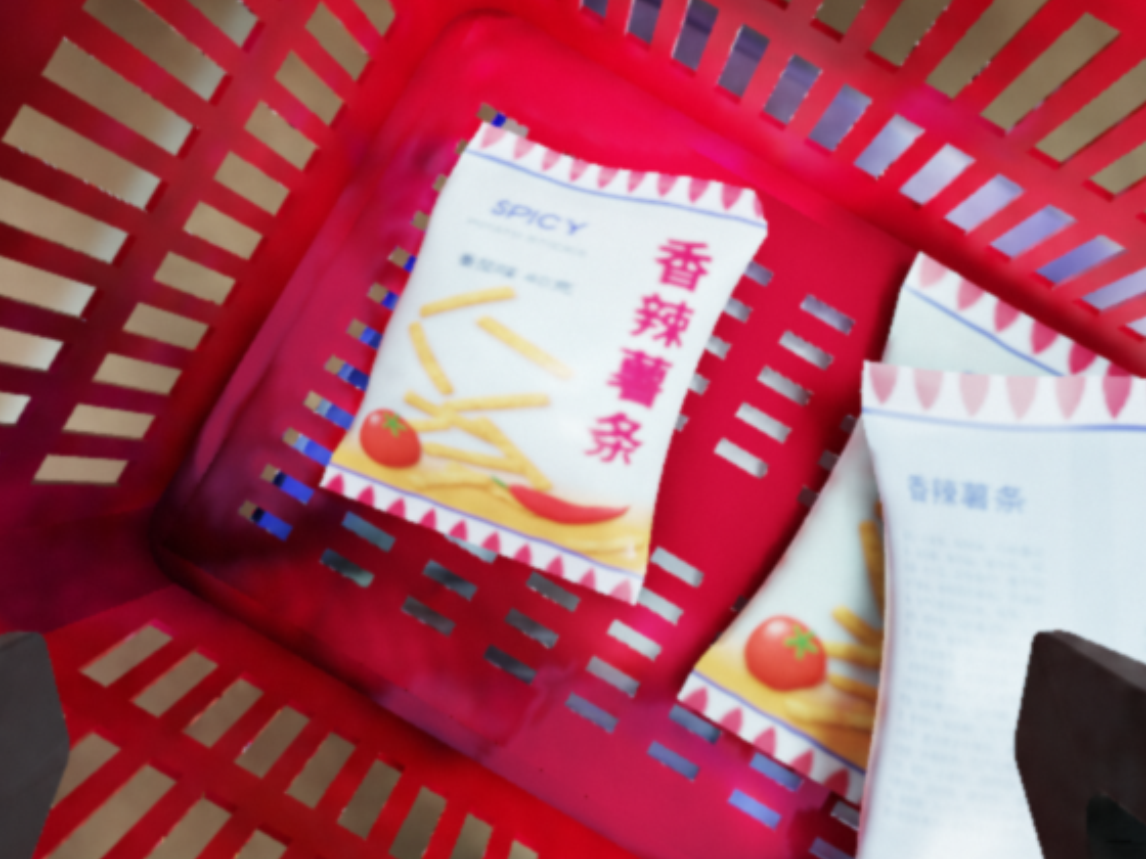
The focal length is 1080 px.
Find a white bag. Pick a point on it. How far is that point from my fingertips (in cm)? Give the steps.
Where the fingertips would meet: pixel (541, 688), depth ≈ 10.0 cm
White bag: pixel (565, 391), depth ≈ 26.0 cm
Ahead = object depth − fingertip depth = 26.0 − 10.0 = 16.0 cm
Right of the fingertips ≈ -0.4 cm
Down from the fingertips ≈ -2.9 cm
Distance = √(ahead² + right² + down²) = √(16.0² + (-0.4)² + (-2.9)²) = 16.3 cm
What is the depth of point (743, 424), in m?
0.293
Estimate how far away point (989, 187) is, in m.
0.307
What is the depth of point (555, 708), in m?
0.292
